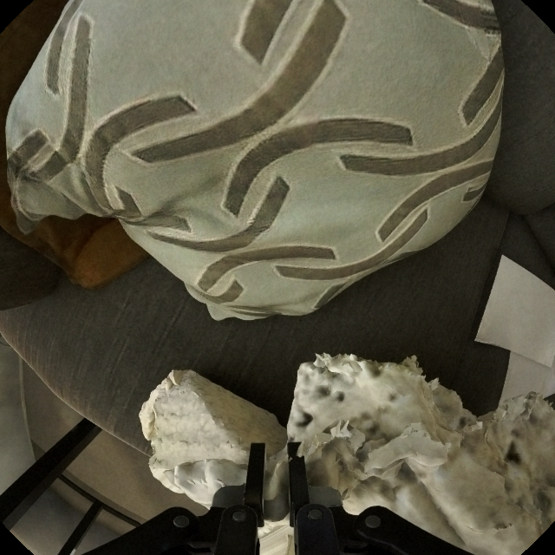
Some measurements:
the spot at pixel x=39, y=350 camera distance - 26.3 centimeters
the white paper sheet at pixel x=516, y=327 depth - 28.9 centimeters
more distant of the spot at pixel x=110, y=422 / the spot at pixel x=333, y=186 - The spot at pixel x=110, y=422
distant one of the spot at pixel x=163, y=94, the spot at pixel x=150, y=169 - The spot at pixel x=150, y=169
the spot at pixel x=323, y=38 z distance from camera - 7.0 centimeters
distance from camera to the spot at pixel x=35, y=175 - 11.2 centimeters
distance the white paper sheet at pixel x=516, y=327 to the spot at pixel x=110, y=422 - 66.4 centimeters
